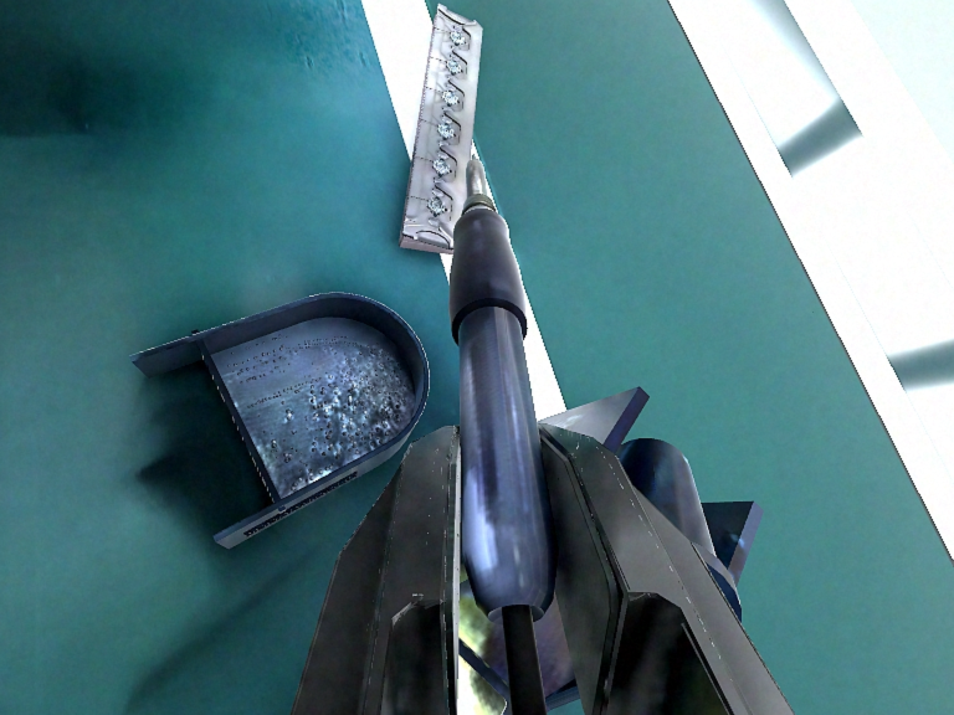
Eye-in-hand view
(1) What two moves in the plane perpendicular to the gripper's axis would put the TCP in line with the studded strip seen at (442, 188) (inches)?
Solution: left by 0.7, up by 1.4
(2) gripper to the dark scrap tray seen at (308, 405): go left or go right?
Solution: left
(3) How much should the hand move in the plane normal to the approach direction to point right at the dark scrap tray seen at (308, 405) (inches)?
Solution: left by 3.1, down by 2.0
